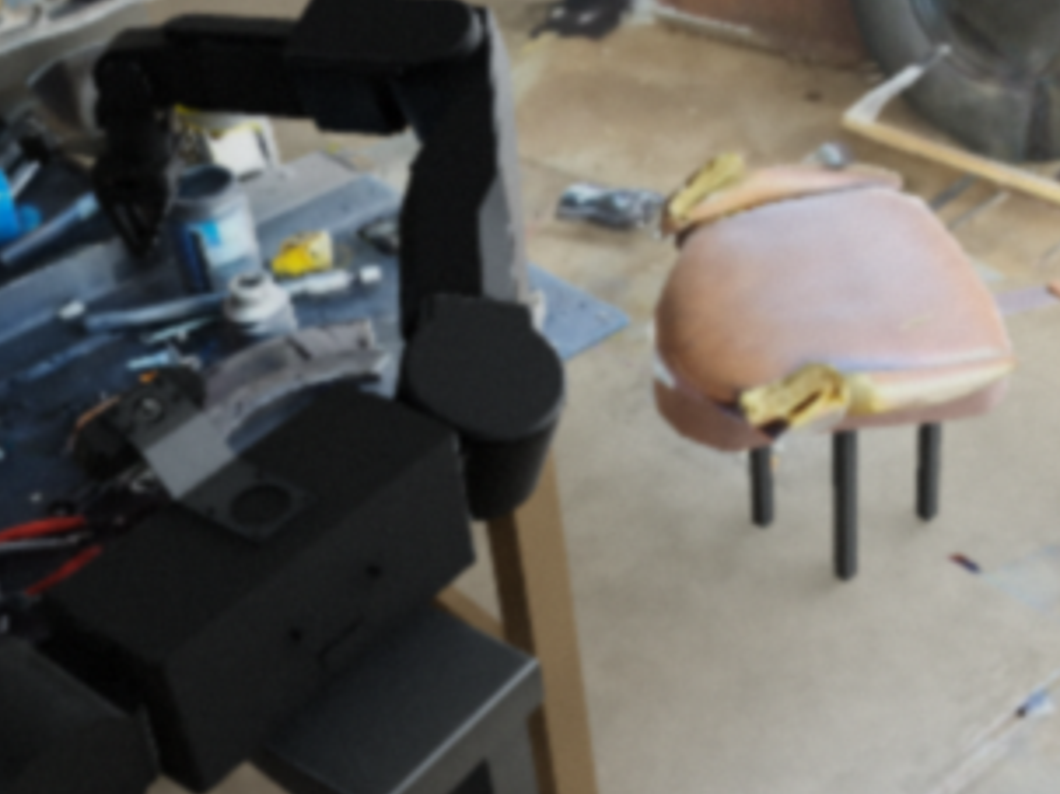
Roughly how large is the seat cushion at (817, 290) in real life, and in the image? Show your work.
Real size ≈ 41.8 cm
Edge pixels: (654, 314), (972, 268)
Size in pixels = √((972 − 654)² + (314 − 268)²) = 321 px
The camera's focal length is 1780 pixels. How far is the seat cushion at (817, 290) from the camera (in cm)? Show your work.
Depth = focal length × real size ÷ size in pixels = 1780 × 41.8 ÷ 321 = 231.8 cm
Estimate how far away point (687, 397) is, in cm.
220.4
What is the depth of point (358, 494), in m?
1.137
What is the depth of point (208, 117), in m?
1.881
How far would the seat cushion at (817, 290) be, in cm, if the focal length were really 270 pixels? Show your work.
Depth = focal length × real size ÷ size in pixels = 270 × 41.8 ÷ 321 = 35.2 cm
